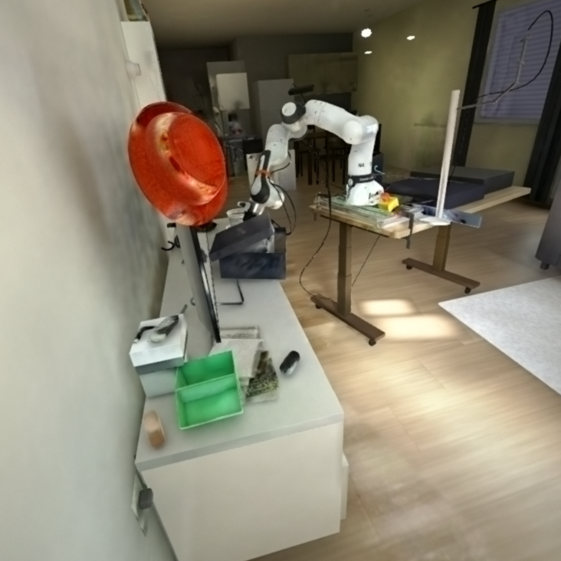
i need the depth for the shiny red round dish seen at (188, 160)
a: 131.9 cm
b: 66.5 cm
b
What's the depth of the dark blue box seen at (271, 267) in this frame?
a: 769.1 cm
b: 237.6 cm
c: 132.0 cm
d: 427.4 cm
c
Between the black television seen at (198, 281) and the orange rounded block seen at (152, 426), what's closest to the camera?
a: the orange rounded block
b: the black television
a
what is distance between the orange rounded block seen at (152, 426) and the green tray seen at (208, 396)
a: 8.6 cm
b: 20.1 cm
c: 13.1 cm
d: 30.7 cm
c
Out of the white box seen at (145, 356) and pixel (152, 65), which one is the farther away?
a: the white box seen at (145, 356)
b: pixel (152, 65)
b
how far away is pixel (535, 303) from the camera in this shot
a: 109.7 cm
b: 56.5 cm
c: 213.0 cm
c
